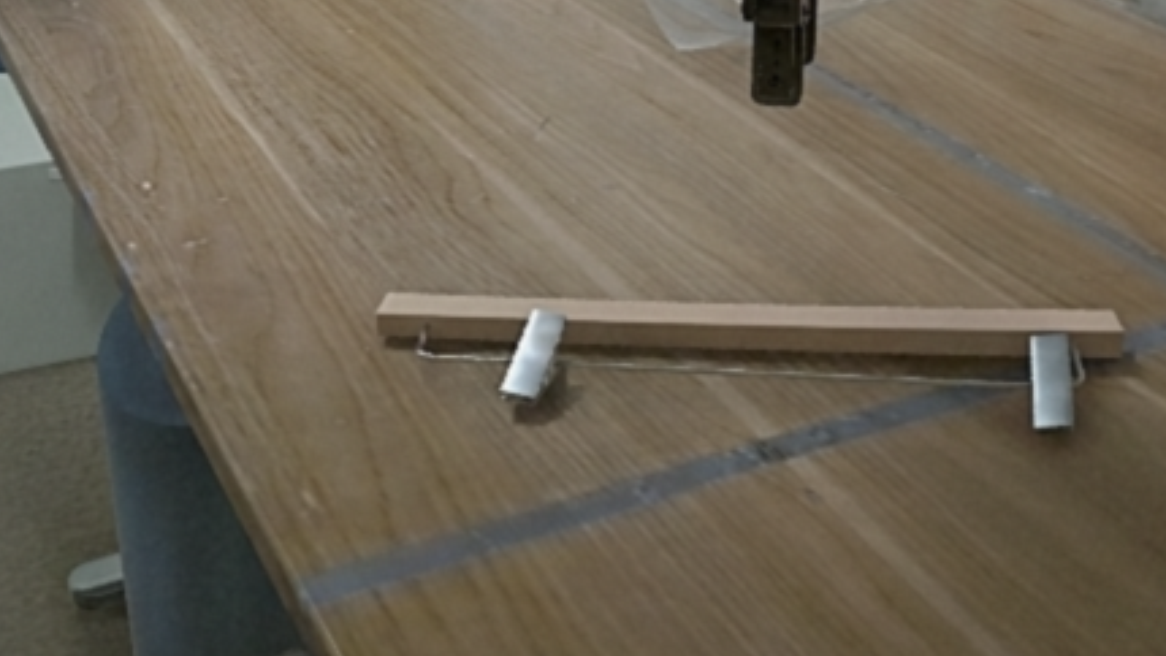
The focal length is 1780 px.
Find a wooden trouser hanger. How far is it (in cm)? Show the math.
Position in the image: (1096, 332)
Edge pixels: (420, 357), (1084, 373)
Apparent span = sqrt((1084 - 420)^2 + (373 - 357)^2) = 664 px
Real span ≈ 29.9 cm
Depth = focal length * real span / apparent span = 1780 * 29.9 / 664 = 80.2 cm
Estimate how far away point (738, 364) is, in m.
0.84
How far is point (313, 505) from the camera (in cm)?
73.9
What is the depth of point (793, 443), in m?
0.78
